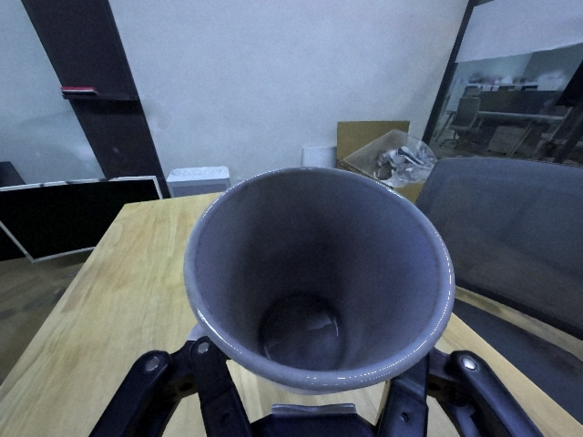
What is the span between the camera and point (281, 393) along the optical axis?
0.660ft

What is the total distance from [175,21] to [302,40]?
720 millimetres

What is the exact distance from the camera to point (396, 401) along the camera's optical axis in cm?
6.7

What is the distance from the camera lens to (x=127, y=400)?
2.79 inches

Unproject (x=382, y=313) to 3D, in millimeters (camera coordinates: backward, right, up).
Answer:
(-90, 41, -43)

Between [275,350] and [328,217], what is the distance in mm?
106

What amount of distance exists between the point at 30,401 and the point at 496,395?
360mm

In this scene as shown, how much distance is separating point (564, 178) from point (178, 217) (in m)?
0.856

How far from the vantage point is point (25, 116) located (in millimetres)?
1023

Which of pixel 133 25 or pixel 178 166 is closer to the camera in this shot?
pixel 133 25

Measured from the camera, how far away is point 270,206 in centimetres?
10.4

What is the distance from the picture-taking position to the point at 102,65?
1.025m

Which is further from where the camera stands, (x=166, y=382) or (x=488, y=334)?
(x=488, y=334)

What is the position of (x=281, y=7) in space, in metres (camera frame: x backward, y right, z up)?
(-1.167, -0.055, 1.217)

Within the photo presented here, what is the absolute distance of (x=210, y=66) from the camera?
1.185 meters

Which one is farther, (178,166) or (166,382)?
(178,166)

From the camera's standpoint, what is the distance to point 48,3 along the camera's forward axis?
34.71 inches
